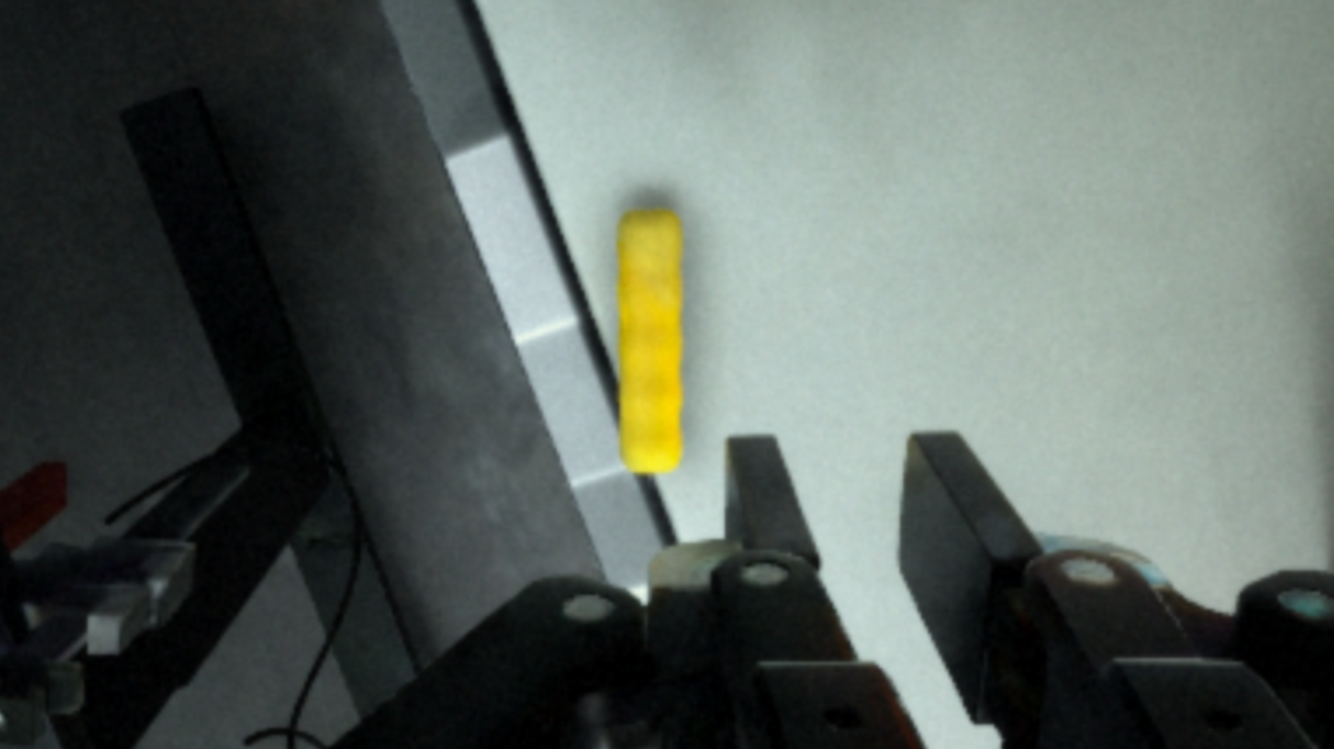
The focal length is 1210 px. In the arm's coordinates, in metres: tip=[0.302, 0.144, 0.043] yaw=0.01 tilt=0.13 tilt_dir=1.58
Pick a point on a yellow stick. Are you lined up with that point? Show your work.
Yellow stick: pixel (659, 334)
Where the gripper would land: (753, 367)
Error right in the picture ≈ -0.020 m
Error up in the picture ≈ 0.009 m
Picture right, in the arm's axes = (cos(yaw), sin(yaw)) = (cos(0.01), sin(0.01)) = (1.000, 0.010)
Picture up, in the arm's axes = (-sin(yaw), cos(yaw)) = (-0.010, 1.000)
Move = error right × picture right + error up × picture up = -0.020 × (1.000, 0.010) + 0.009 × (-0.010, 1.000) = (-0.020, 0.009) m
Target = tip + move = (0.302, 0.144) + (-0.020, 0.009) = (0.282, 0.153) m
Distance to move = √((-0.020)² + 0.009²) = 0.022 m
Lined up (within 0.02 m)? 0.022 ≥ 0.02, so no
